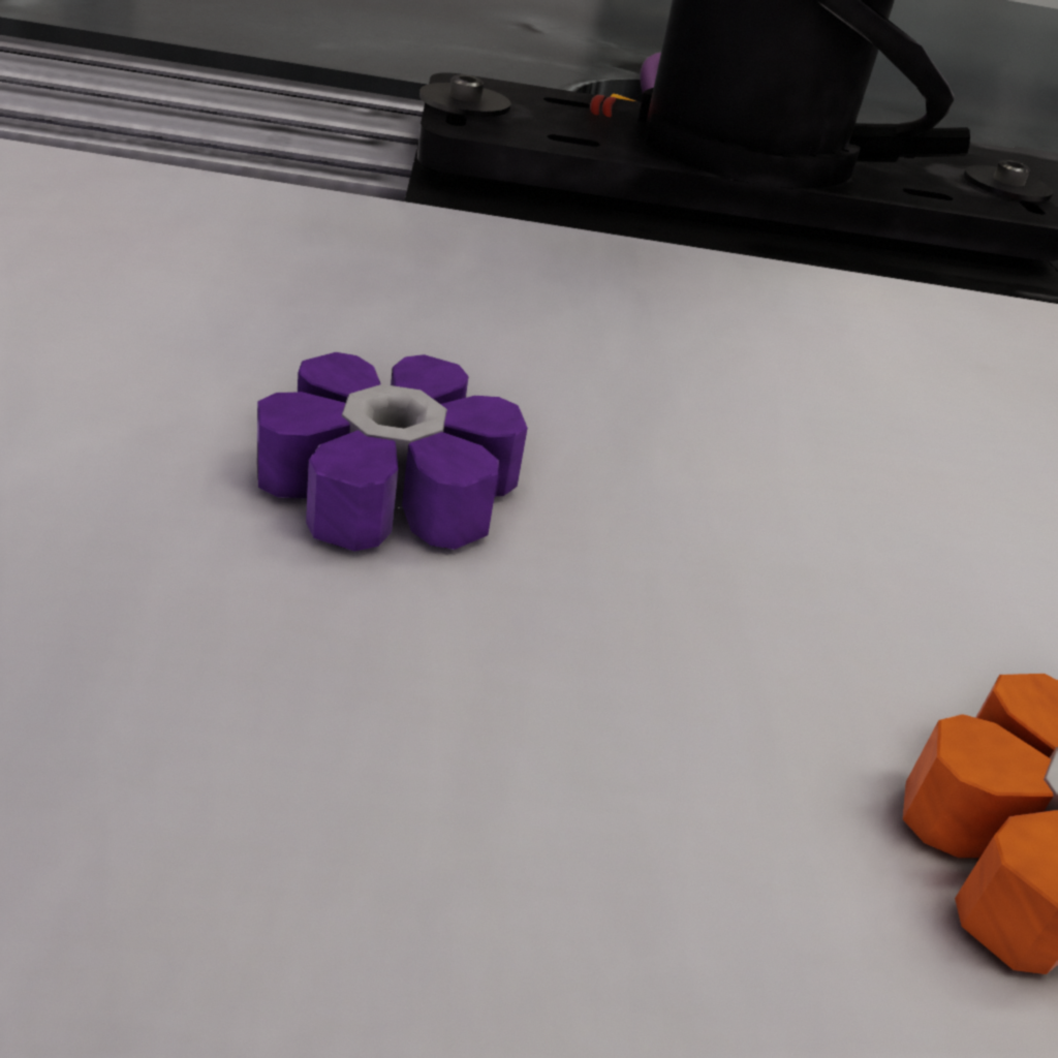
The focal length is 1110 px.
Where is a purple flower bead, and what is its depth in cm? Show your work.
Location: (454, 467)
Endpoints: (257, 452), (523, 452)
Apparent size = 523 - 257 = 266 px
Physical size ≈ 4.5 cm
Depth = focal length × physical size / apparent size = 1110 × 4.5 / 266 = 18.8 cm
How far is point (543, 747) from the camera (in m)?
0.151
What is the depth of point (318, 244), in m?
0.272
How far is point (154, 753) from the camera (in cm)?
14.0
